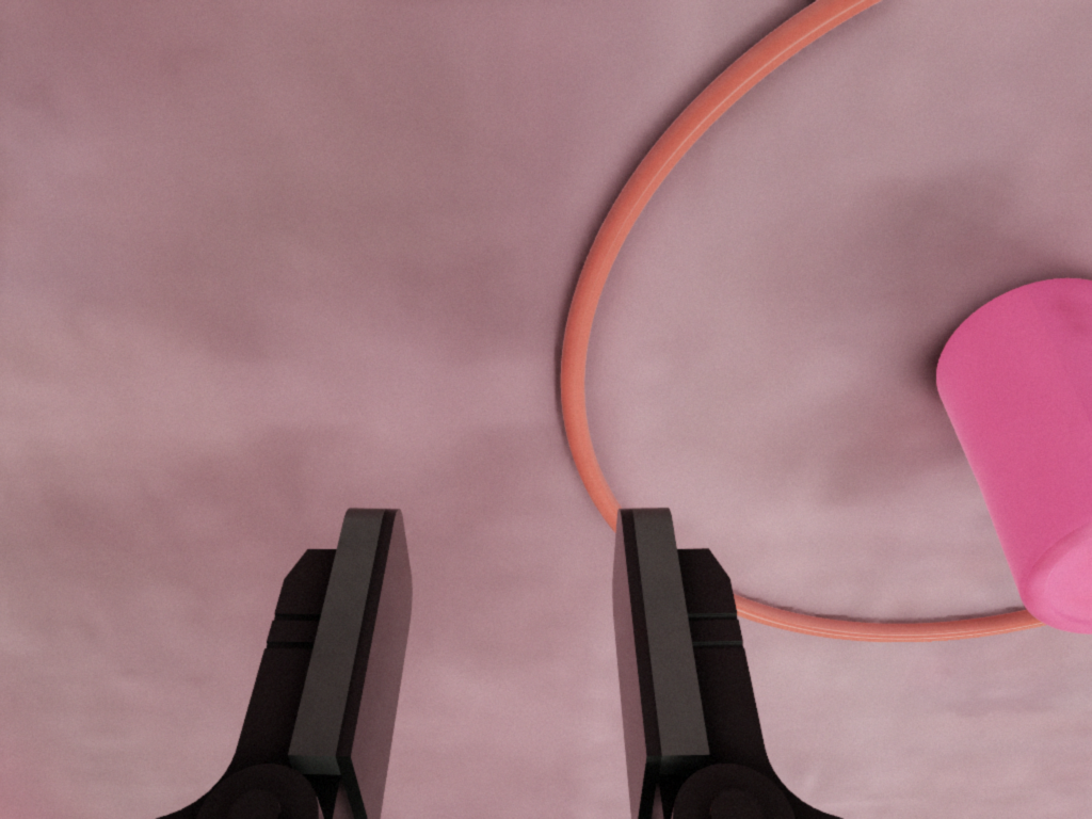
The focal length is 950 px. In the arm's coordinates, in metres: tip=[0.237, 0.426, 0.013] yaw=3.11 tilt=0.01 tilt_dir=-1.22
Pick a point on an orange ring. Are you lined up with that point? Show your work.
Orange ring: at (643, 178)
Spot straight below the gripper: (517, 390)
Error right in the image ≈ 0.018 m
Error up in the image ≈ 0.041 m
Image right, in the arm's axes = (cos(yaw), sin(yaw)) = (cos(3.11), sin(3.11)) = (-1.000, 0.032)
Image up, in the arm's axes = (-sin(yaw), cos(yaw)) = (-0.032, -1.000)
Move = error right * image right + error up * image up = 0.018 * (-1.000, 0.032) + 0.041 * (-0.032, -1.000) = (-0.019, -0.040) m
Goal = tip + move = (0.237, 0.426) + (-0.019, -0.040) = (0.218, 0.386) m
Distance to move = sqrt((-0.019)^2 + (-0.040)^2) = 0.044 m
Lined up (within 0.02 m)? 0.044 >= 0.02, so no
